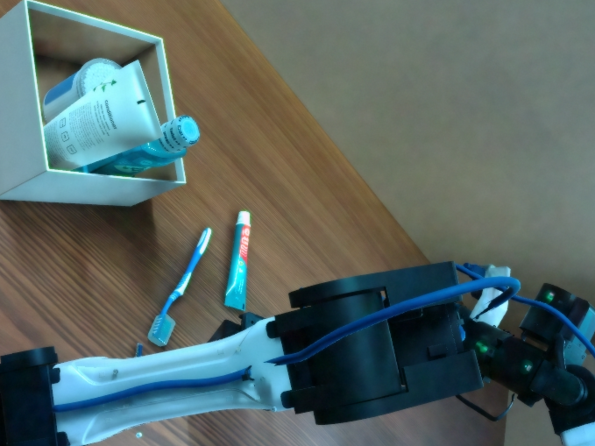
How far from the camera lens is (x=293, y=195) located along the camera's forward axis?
117.6cm

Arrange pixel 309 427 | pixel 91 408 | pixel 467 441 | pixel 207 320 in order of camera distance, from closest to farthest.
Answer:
1. pixel 91 408
2. pixel 207 320
3. pixel 309 427
4. pixel 467 441

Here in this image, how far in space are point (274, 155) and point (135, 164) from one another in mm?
392

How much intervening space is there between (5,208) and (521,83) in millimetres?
768

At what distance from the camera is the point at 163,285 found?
0.917 metres

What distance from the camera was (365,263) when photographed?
1.292 metres

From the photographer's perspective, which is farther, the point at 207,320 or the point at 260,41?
the point at 260,41

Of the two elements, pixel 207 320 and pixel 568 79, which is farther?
pixel 568 79

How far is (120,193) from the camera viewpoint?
83.4 cm

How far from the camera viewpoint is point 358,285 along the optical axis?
476 mm

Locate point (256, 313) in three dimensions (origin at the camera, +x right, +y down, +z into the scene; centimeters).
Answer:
(-5.9, 12.9, 103.7)

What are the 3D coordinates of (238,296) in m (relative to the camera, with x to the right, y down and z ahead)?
(-0.080, 0.101, 0.998)

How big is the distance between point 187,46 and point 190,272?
1.137 ft

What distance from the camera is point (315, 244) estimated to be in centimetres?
119.1

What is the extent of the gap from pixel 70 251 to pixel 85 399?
1.036 ft

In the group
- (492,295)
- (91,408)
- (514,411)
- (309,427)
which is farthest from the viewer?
(514,411)

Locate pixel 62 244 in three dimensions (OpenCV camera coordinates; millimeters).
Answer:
(-264, 25, 817)

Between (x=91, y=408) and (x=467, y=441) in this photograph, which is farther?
(x=467, y=441)

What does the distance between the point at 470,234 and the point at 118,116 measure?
0.862 m

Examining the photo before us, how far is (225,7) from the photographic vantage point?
1.164 meters

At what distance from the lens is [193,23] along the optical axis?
3.584 feet

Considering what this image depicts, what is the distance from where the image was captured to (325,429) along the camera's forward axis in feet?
3.576

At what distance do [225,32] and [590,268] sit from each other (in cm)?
79.6
